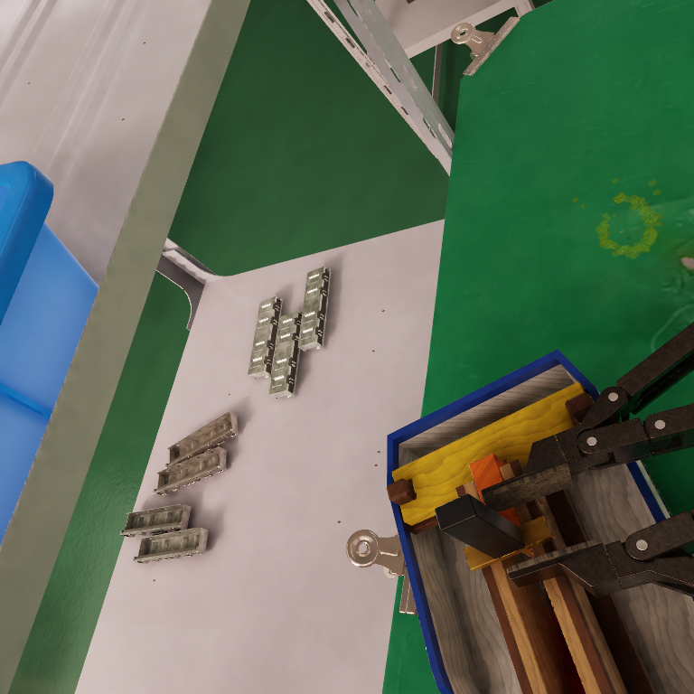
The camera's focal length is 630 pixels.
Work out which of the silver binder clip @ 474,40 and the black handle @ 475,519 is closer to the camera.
the black handle
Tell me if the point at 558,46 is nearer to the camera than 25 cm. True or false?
false
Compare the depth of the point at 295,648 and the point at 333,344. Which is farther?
the point at 333,344
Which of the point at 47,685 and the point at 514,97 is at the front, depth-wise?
the point at 514,97
